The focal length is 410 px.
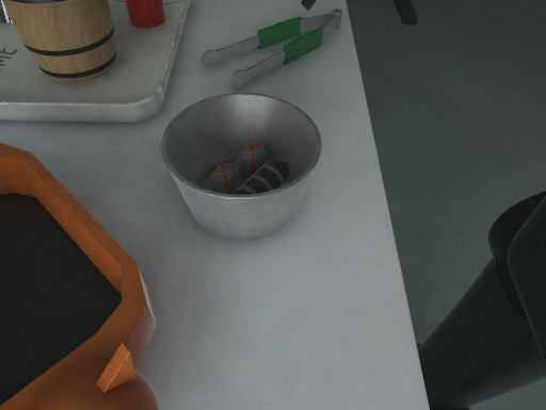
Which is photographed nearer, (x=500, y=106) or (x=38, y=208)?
(x=38, y=208)

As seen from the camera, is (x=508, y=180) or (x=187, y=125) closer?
(x=187, y=125)

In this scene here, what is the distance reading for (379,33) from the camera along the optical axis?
6.753 feet

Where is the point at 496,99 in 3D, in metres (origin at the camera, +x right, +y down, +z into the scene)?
(0.925, -0.435, 1.715)

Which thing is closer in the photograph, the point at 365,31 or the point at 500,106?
the point at 500,106

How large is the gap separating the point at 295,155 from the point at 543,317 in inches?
8.52

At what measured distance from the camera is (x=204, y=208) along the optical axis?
0.279 metres

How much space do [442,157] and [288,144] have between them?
1.289 meters

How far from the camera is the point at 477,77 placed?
182.2 cm

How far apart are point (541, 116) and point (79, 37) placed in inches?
70.11

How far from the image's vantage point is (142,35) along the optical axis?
1.631 ft

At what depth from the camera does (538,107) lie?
1.689 m

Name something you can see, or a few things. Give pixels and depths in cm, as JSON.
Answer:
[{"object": "pail", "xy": [194, 142], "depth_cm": 32.8}]

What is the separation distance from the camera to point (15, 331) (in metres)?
0.230

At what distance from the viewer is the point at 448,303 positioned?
3.614 feet

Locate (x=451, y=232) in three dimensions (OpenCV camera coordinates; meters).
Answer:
(0.542, 0.083, 1.258)

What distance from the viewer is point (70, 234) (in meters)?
0.268

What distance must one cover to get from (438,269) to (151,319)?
1095 millimetres
